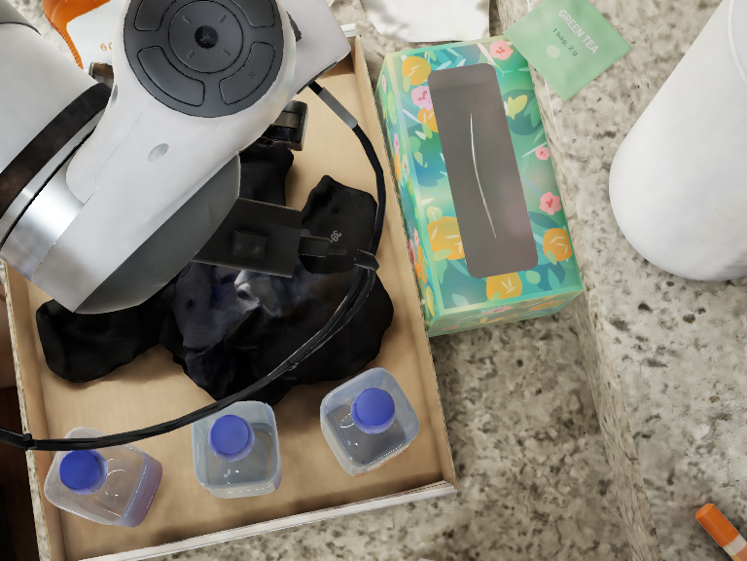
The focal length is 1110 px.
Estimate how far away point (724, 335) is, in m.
0.85
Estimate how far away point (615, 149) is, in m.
0.88
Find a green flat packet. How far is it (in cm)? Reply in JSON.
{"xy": [569, 53], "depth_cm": 88.8}
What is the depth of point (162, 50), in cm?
47.3
